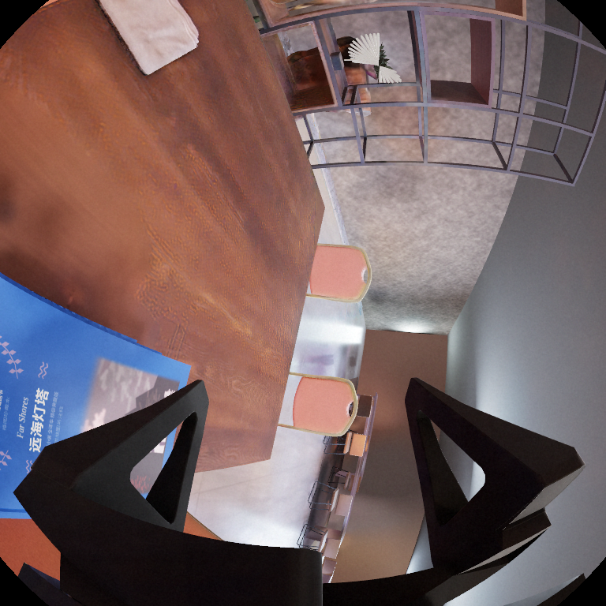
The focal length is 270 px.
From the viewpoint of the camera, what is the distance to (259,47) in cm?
51.1

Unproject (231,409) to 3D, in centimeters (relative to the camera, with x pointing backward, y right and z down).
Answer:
(-57.8, -16.4, 24.3)

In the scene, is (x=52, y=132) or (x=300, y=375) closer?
(x=52, y=132)

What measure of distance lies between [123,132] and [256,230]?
0.398 metres

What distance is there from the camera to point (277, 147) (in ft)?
2.267

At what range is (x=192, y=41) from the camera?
30.2 centimetres

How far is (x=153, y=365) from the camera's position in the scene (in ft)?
0.671

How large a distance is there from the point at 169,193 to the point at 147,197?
0.152 ft

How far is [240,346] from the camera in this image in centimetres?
60.6

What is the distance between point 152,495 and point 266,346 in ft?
2.156

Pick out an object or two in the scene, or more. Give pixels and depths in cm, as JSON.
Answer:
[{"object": "white fan sculpture", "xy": [372, 53], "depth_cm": 90.9}]

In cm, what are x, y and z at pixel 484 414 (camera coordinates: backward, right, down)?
(-6.4, 5.4, 3.3)

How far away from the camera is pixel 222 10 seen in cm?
34.2

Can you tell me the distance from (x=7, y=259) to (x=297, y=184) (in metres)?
0.826

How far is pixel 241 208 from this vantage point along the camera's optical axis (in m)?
0.568

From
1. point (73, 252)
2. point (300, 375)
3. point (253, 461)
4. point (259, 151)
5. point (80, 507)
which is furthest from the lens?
point (300, 375)

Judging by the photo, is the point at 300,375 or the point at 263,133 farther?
the point at 300,375

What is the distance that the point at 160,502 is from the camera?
74 millimetres
